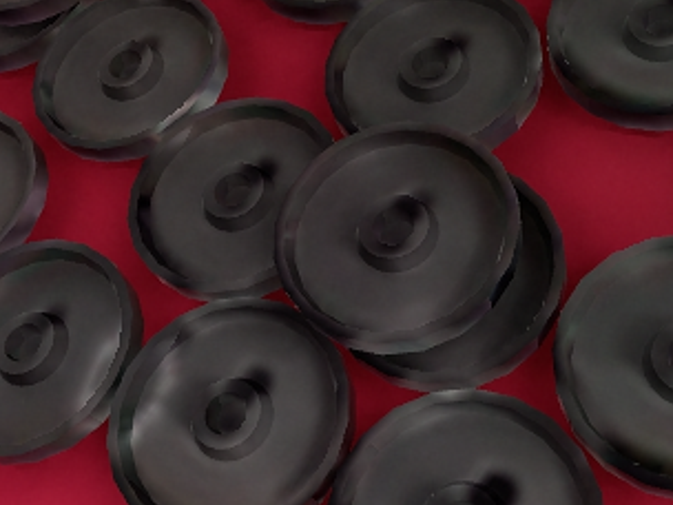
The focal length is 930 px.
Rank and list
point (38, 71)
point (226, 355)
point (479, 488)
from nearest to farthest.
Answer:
1. point (479, 488)
2. point (226, 355)
3. point (38, 71)

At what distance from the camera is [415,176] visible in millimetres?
133

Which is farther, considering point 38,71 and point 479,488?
point 38,71

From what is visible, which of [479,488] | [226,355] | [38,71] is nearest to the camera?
[479,488]

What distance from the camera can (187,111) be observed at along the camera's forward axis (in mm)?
153

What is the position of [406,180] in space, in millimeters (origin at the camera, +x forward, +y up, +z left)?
(133, 10, -10)

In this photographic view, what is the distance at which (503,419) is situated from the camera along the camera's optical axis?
0.388 feet

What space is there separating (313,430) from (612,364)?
1.59 inches

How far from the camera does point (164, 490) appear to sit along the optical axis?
126 millimetres

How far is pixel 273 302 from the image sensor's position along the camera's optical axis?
13.2cm

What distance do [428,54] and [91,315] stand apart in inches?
2.60

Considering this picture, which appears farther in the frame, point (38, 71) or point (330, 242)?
point (38, 71)

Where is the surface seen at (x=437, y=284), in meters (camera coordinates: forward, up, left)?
(0.124, -0.004, -0.014)

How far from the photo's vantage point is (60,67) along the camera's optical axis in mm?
169

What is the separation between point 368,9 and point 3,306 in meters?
0.075

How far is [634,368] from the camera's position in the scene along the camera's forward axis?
0.116 metres

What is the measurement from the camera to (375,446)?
0.120 meters

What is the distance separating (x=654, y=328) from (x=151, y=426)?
0.070 m

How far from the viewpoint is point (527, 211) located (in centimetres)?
13.0

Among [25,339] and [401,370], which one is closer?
[401,370]

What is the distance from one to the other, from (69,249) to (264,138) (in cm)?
3.5

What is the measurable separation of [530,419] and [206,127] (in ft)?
0.237

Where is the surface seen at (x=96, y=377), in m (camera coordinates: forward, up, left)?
(0.138, -0.018, 0.035)
